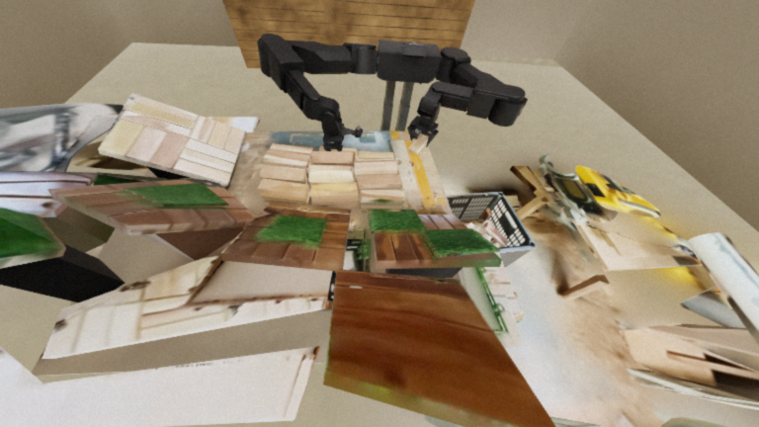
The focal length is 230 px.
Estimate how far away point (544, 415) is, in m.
0.268
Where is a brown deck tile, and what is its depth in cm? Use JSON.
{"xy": [215, 212], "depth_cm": 62.7}
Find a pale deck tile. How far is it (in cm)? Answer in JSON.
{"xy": [185, 154], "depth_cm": 75.9}
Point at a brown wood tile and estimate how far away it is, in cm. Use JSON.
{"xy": [297, 241], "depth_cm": 56.4}
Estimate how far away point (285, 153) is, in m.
0.785
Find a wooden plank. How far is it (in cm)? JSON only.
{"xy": [344, 176], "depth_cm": 76.5}
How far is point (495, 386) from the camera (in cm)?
29.0
